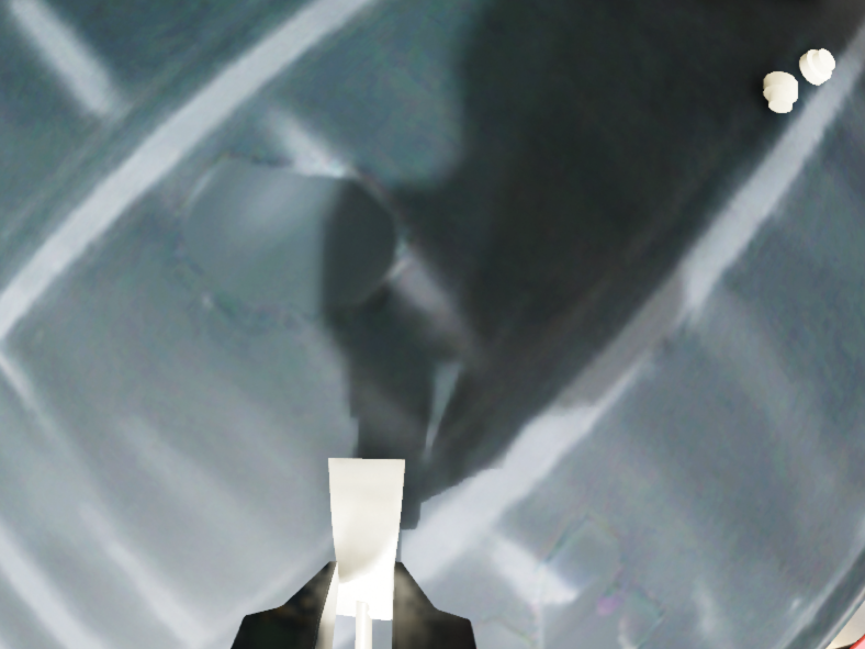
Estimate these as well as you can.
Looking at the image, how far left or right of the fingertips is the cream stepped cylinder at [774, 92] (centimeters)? To line the gripper up with the cream stepped cylinder at [774, 92], it needs to move 12.6 cm right.
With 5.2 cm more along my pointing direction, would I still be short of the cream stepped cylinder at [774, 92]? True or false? False.
